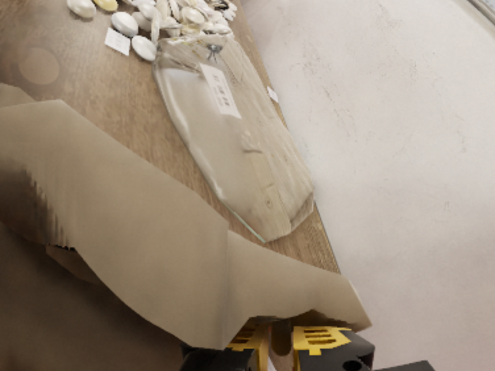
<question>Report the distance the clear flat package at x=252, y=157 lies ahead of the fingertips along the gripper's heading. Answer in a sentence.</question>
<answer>The axial distance from the jaws to the clear flat package at x=252, y=157 is 23.0 centimetres.</answer>
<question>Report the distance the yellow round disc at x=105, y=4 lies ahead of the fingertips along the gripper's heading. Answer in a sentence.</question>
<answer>The axial distance from the jaws to the yellow round disc at x=105, y=4 is 11.8 centimetres.</answer>
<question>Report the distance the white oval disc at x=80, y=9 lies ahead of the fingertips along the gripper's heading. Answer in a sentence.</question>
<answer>The axial distance from the jaws to the white oval disc at x=80, y=9 is 7.8 centimetres.</answer>
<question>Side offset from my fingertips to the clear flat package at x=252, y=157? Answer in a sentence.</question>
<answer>The lateral offset of the clear flat package at x=252, y=157 from the gripper fingertips is 4.2 centimetres to the left.</answer>
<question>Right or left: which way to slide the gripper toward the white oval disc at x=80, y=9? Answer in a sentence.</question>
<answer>Relative to my fingers, the white oval disc at x=80, y=9 is on my left.</answer>
